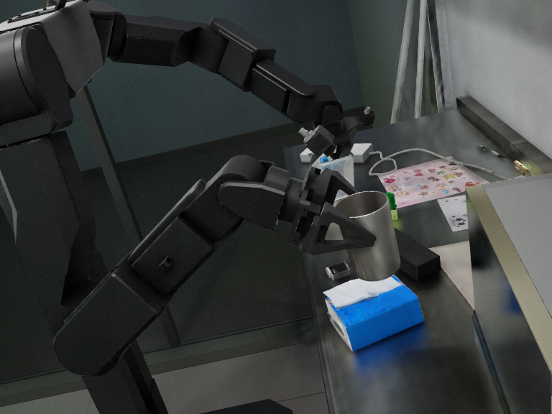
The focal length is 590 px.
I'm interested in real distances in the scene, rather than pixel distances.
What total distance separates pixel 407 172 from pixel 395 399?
0.776 m

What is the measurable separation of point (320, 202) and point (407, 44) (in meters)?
1.336

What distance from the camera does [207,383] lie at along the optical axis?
219.3cm

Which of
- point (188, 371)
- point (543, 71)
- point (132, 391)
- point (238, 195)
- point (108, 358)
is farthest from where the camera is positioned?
point (188, 371)

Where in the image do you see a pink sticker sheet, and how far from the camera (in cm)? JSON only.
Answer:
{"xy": [412, 190], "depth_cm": 144.6}

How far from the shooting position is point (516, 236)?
65.8 centimetres

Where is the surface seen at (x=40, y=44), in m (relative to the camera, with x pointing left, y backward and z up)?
(0.305, -0.769, 0.211)

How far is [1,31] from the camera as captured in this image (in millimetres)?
811

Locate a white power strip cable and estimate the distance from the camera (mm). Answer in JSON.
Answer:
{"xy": [377, 174], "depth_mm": 1561}

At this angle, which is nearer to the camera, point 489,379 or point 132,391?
point 489,379

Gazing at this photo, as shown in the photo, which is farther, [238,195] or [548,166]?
[548,166]

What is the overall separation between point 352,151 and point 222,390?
3.373 ft

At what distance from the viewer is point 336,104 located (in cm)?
129.1

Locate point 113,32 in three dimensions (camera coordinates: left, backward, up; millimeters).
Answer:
(312, -1141, 335)

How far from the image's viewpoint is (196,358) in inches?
91.81

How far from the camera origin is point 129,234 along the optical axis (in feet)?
7.161

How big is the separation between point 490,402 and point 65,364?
59.5cm

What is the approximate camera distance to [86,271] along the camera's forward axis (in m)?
0.877

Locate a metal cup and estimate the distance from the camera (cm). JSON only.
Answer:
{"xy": [368, 267], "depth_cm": 74.3}

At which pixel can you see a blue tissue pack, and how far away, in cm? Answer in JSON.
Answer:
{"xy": [349, 309], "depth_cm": 100.4}

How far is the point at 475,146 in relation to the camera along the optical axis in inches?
62.66
